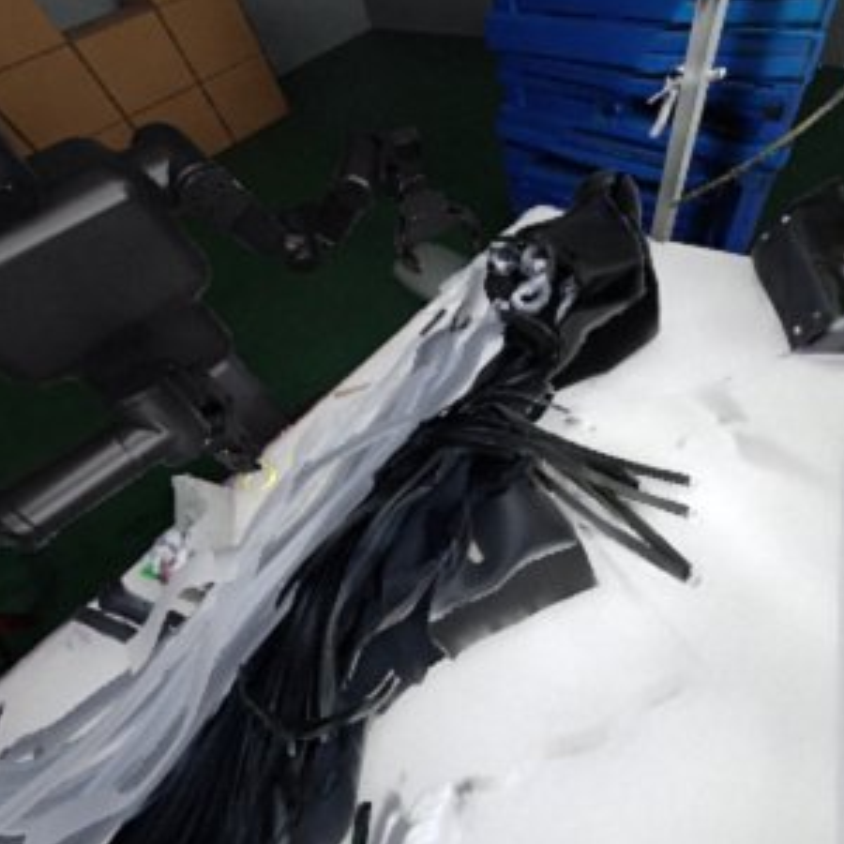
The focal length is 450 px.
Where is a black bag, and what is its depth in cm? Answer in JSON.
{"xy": [628, 299], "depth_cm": 80.7}
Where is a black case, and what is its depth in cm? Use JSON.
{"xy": [820, 282], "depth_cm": 77.0}
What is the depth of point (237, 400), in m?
0.963
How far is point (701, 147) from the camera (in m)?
1.202
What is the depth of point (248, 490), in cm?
86.0
